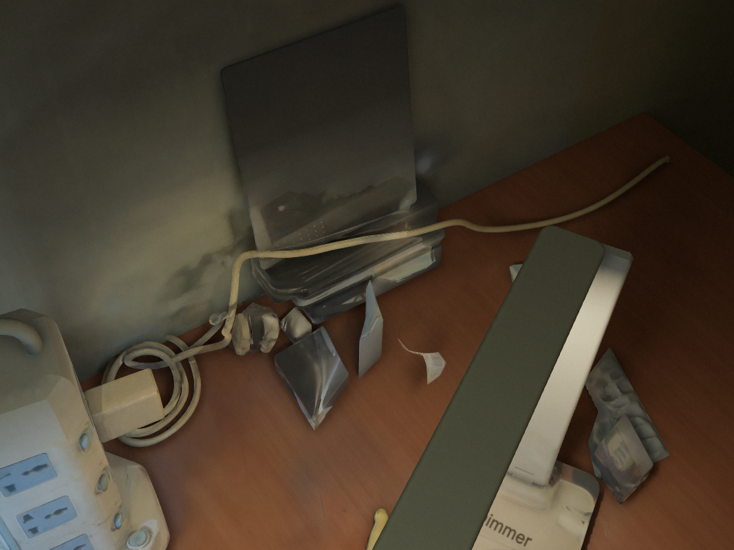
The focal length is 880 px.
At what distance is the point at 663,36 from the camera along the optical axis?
1036 millimetres

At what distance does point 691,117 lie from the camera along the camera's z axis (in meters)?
1.215

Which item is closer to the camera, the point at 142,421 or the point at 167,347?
the point at 142,421

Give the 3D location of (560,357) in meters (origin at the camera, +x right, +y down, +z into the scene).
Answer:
(0.133, 0.057, 0.608)

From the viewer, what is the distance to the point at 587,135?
3.558 feet

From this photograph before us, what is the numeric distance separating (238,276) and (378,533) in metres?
0.252

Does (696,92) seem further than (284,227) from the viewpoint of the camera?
Yes

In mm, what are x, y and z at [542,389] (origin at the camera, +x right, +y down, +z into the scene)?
(91, 59, 458)

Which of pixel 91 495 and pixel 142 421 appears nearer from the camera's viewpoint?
pixel 91 495

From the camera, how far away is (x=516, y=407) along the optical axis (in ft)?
1.473

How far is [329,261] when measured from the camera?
2.779 feet

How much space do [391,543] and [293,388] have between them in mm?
425

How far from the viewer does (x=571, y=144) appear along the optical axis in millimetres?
1078

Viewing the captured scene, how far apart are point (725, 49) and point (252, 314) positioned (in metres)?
0.719

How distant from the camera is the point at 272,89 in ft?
2.369

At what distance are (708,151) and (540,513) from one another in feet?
2.586

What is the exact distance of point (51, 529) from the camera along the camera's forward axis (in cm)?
63.0
